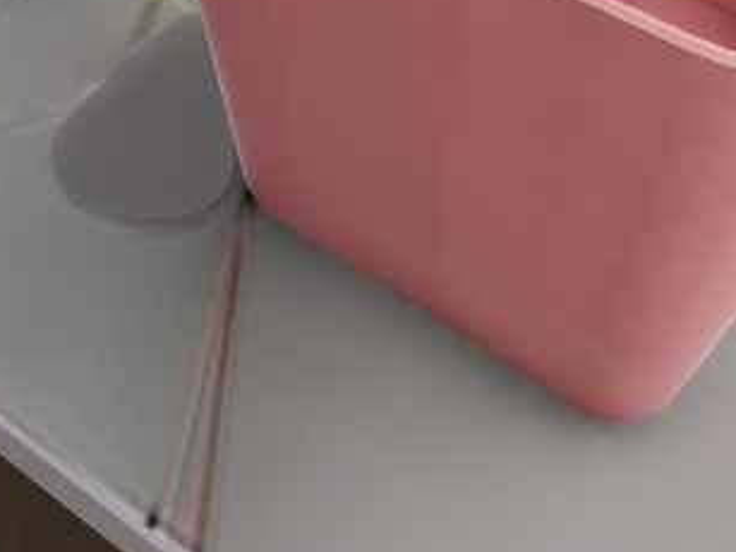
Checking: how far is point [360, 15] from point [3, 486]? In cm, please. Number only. 95.5
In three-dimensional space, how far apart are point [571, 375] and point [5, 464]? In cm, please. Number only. 93.3
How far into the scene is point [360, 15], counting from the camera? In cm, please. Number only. 17.0
